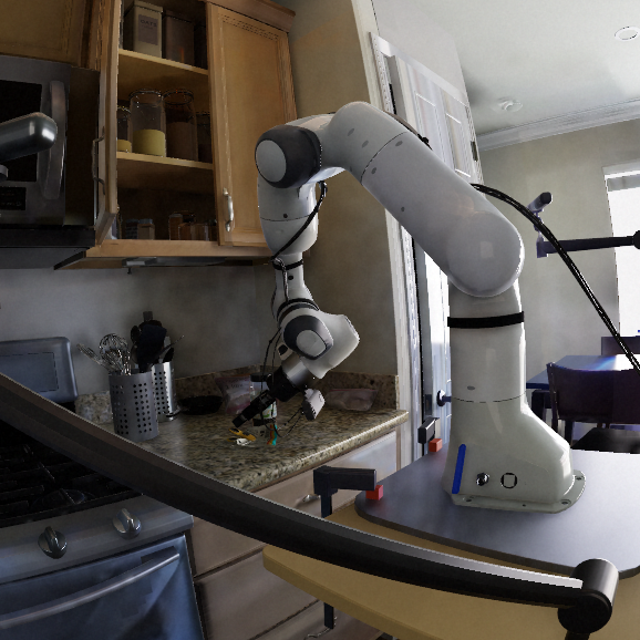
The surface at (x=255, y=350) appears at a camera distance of 1.7 metres.
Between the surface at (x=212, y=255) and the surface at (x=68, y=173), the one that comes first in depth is the surface at (x=68, y=173).
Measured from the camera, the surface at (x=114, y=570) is 0.6 metres away.
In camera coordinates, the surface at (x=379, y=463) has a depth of 1.2 metres.
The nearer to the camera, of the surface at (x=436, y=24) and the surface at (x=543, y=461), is the surface at (x=543, y=461).
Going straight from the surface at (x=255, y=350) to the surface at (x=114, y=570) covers 1.2 metres.
